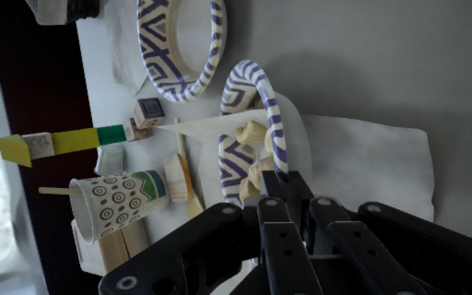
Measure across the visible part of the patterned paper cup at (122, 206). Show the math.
Physical span ≈ 13.2 cm
Opposite edges: (72, 213), (168, 201)
Span in pixels = √((168 − 72)² + (213 − 201)²) = 97 px
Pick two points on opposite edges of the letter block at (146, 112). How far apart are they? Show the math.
Physical span ≈ 4.2 cm
Opposite edges: (133, 117), (162, 107)
Span in pixels = √((162 − 133)² + (117 − 107)²) = 31 px
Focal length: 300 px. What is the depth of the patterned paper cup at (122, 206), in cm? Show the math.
Depth = focal length × physical span / span in pixels = 300 × 13.2 / 97 = 40.8 cm
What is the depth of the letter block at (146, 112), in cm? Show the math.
Depth = focal length × physical span / span in pixels = 300 × 4.2 / 31 = 40.6 cm
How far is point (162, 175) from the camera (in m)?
0.44
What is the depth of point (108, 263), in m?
0.49
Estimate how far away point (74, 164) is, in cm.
109.8
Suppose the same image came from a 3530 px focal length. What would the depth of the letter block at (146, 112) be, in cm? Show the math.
Depth = focal length × physical span / span in pixels = 3530 × 4.2 / 31 = 478.3 cm
